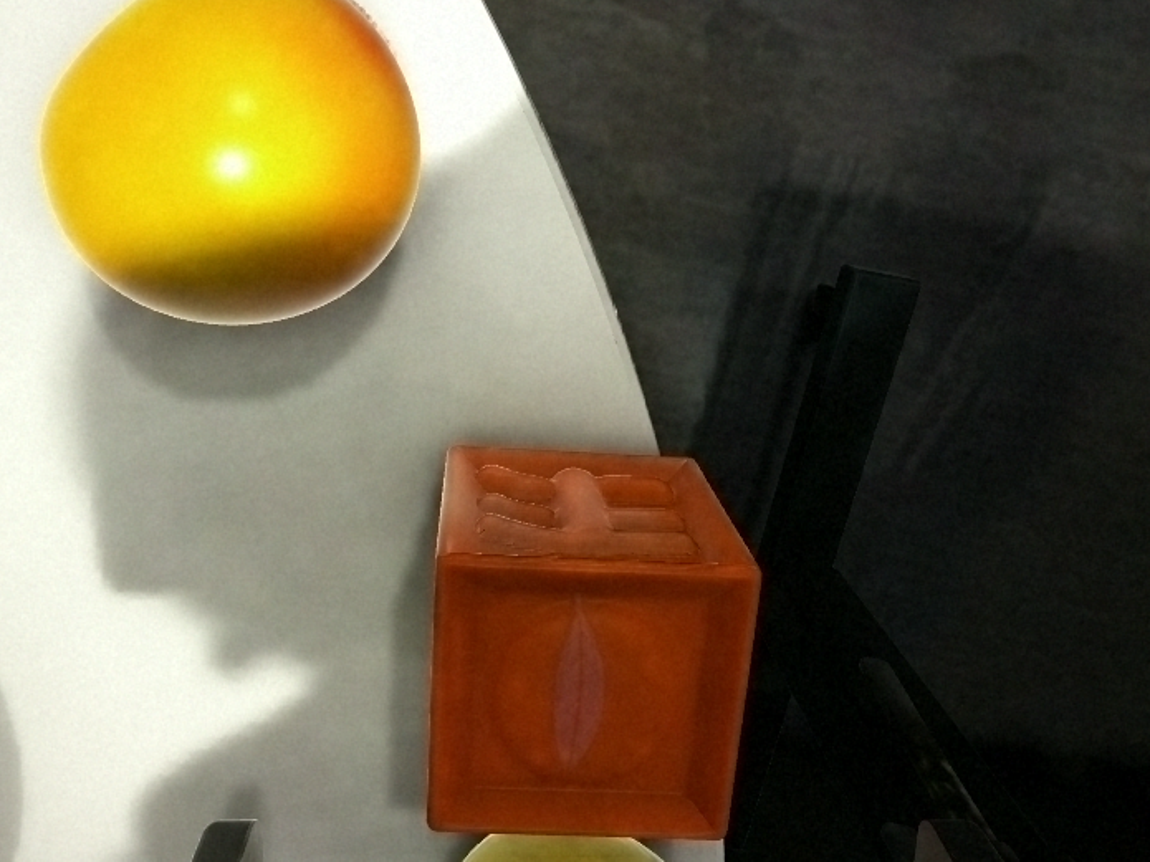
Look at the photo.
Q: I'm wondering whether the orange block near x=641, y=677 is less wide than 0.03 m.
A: Nope
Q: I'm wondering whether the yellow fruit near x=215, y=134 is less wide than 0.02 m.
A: Nope
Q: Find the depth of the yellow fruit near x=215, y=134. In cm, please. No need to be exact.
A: 14 cm
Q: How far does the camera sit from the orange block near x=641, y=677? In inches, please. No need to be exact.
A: 7 in
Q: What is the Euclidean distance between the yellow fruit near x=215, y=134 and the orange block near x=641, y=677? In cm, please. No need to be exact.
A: 11 cm
